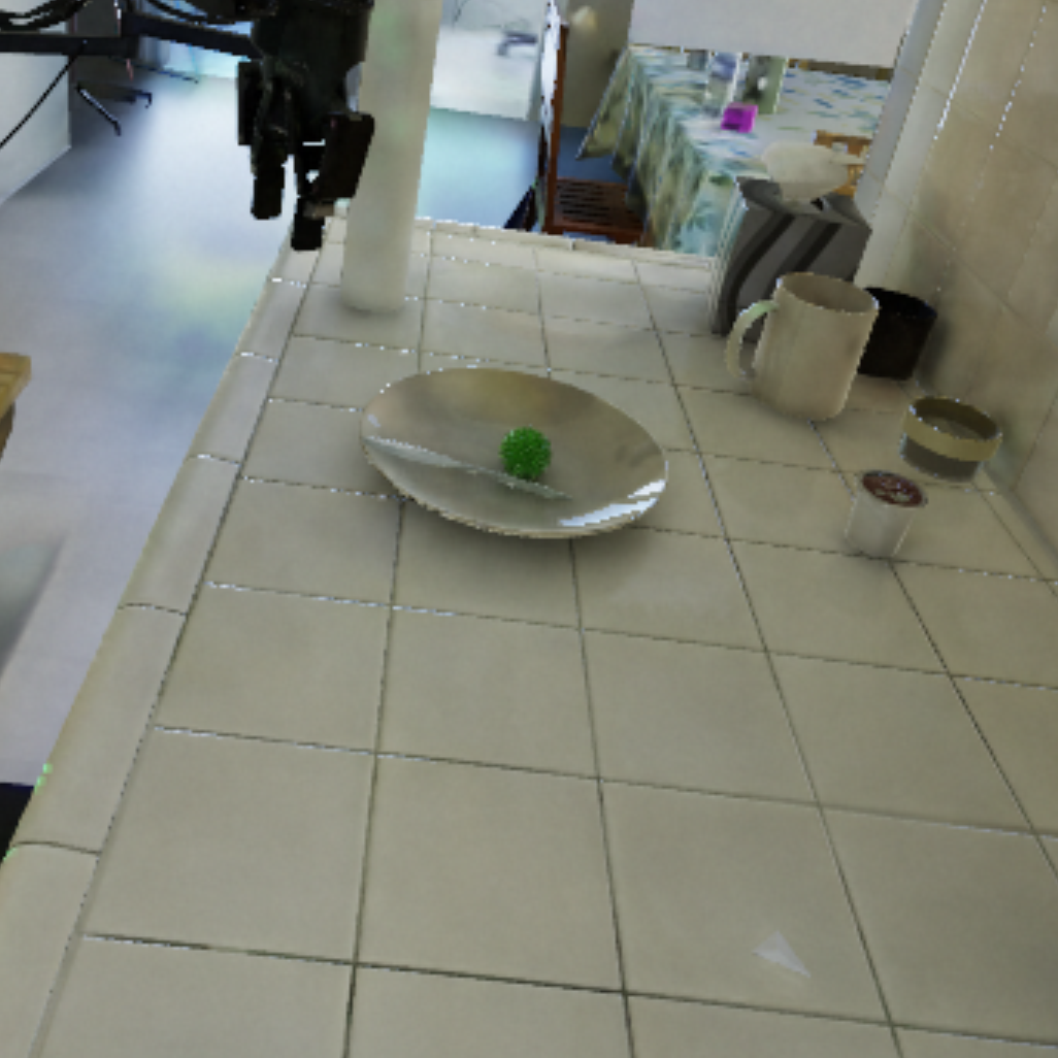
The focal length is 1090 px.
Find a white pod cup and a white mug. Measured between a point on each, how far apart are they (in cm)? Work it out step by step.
White pod cup: at (870, 518), depth ≈ 73.6 cm
White mug: at (799, 313), depth ≈ 88.2 cm
Gap across the image ≈ 14.8 cm
Depth gap = 88.2 - 73.6 = 14.6 cm
Straight-line distance = sqrt(gap across the image^2 + depth gap^2) = sqrt(14.8^2 + 14.6^2) = 20.8 cm
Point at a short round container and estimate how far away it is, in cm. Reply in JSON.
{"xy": [941, 443], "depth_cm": 83.9}
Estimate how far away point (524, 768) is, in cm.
54.4
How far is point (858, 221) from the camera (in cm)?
99.2
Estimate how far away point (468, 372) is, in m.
0.848
